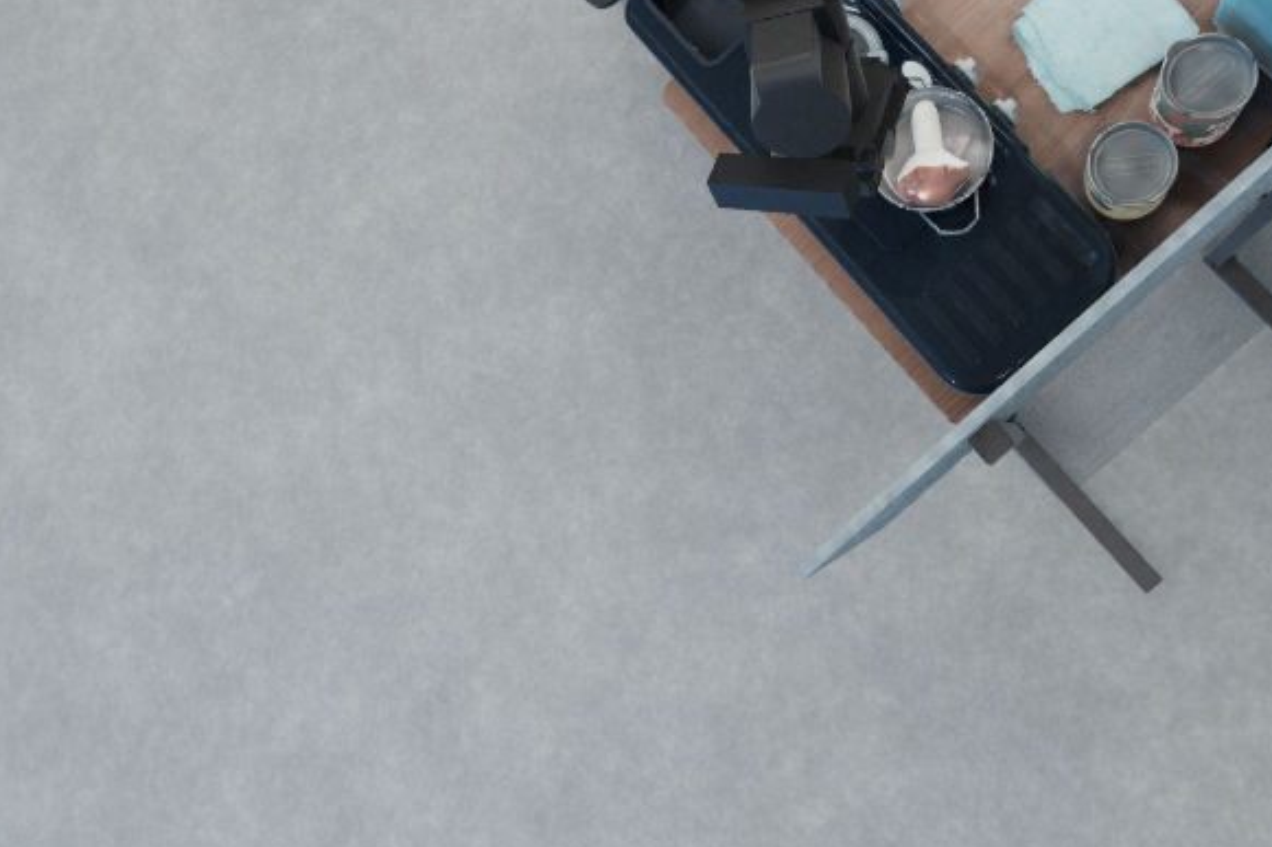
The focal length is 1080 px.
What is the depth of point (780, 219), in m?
0.94
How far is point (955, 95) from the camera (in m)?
0.83
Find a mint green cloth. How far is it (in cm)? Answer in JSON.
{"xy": [1080, 38], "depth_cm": 88.7}
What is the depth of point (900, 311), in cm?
85.9
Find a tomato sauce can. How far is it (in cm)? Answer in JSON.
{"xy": [1189, 110], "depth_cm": 79.5}
